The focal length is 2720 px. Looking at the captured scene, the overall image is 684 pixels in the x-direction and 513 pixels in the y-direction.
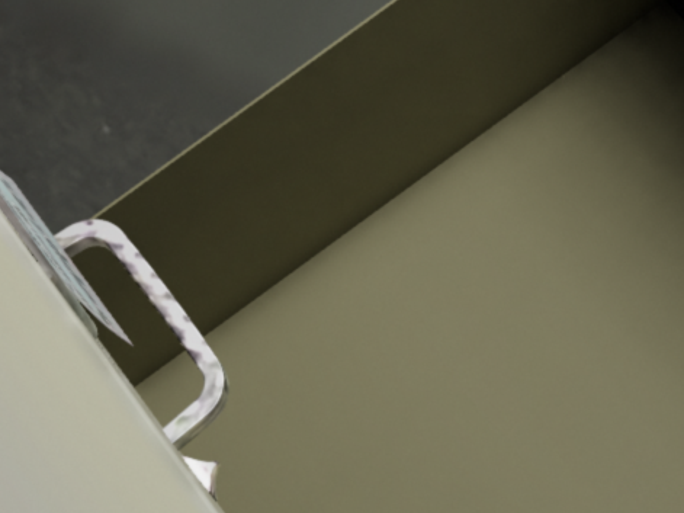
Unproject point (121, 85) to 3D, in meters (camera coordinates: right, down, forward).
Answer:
(-0.214, -0.166, 2.638)

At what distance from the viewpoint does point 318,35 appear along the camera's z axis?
2619 millimetres

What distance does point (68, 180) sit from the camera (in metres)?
2.607

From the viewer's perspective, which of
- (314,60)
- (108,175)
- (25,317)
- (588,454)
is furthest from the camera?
(108,175)

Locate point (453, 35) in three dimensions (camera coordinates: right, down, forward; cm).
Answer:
(5.3, -10.6, 130.4)

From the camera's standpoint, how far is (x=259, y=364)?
1.376 meters

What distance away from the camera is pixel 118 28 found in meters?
2.663

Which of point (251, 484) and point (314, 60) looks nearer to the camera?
point (314, 60)

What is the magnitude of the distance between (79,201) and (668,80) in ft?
4.178

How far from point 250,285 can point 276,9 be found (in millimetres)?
1288

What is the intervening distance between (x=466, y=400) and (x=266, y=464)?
0.344 feet

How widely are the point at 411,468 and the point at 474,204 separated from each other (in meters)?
0.144

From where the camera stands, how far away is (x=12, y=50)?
105.32 inches

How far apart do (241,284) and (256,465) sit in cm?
9.2

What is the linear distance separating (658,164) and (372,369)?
178 millimetres

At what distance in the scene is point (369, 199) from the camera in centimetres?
138.2

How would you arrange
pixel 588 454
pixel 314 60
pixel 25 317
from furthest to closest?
1. pixel 588 454
2. pixel 314 60
3. pixel 25 317

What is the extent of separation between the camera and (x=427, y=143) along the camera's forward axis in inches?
54.07

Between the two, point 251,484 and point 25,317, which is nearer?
point 25,317

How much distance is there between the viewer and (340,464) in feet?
4.420

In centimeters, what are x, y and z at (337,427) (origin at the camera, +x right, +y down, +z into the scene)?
(-0.2, 8.5, 135.5)

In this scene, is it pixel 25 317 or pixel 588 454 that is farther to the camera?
pixel 588 454

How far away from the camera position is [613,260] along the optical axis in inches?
53.63
